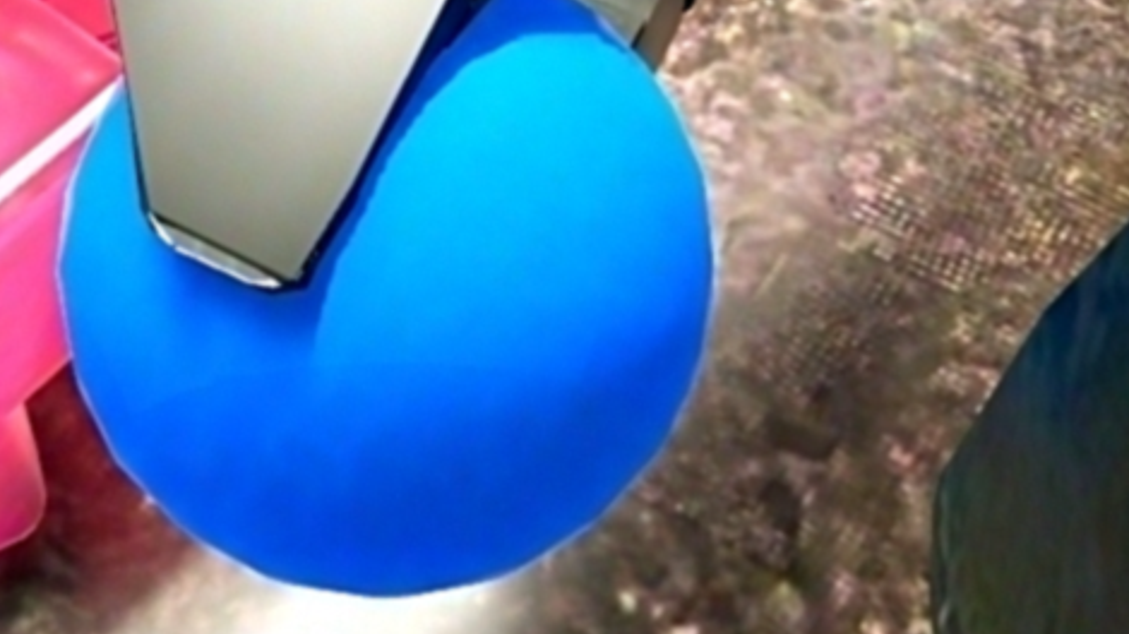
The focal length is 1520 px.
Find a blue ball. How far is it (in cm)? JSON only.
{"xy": [306, 450], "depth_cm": 10.8}
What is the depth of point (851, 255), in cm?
35.9
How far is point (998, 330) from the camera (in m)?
0.347
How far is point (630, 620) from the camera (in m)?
0.306
